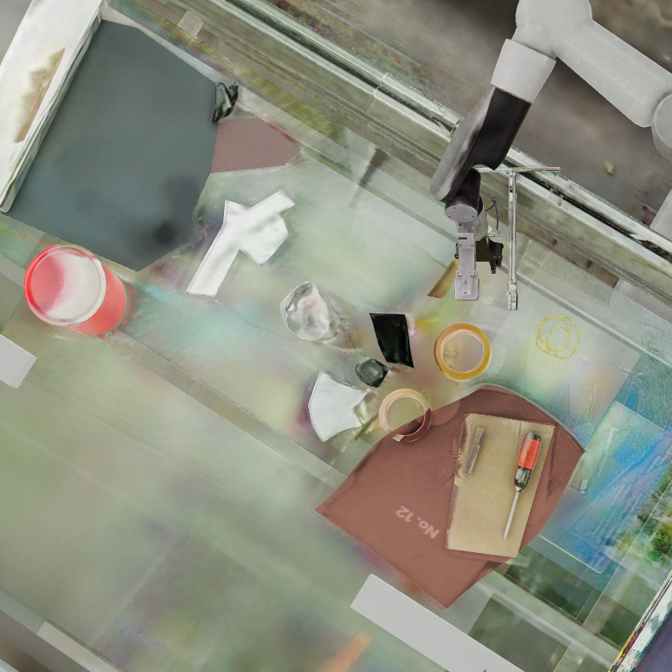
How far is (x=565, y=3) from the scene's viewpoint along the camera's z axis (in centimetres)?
286.2

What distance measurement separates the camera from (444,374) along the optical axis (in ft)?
10.614

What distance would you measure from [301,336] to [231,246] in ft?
0.769

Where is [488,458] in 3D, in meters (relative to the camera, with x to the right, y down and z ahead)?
(0.289, 0.232, 3.215)

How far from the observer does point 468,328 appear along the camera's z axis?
3202 millimetres

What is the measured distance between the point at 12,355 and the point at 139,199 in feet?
4.452

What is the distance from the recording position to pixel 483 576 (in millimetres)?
3190

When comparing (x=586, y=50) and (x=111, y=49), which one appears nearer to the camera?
(x=586, y=50)

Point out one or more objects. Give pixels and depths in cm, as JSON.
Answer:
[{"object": "dark grey sheet", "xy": [148, 135], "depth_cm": 337.9}, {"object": "red container", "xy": [69, 279], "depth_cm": 315.3}, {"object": "white paper cutout", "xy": [242, 225], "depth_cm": 333.4}, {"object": "reddish-brown panel", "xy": [246, 150], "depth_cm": 335.2}, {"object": "reddish-brown sheet", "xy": [369, 506], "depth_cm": 323.0}]

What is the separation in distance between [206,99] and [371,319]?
0.557 meters

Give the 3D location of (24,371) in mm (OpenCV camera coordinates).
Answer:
(-375, 43, 2052)

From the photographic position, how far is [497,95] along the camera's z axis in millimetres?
2899

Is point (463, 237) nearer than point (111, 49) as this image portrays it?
Yes

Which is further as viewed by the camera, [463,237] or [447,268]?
[447,268]

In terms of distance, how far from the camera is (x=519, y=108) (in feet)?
9.517

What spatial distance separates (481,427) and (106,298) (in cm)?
74.8

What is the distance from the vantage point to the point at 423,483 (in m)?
3.226

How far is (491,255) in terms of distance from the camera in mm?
3132
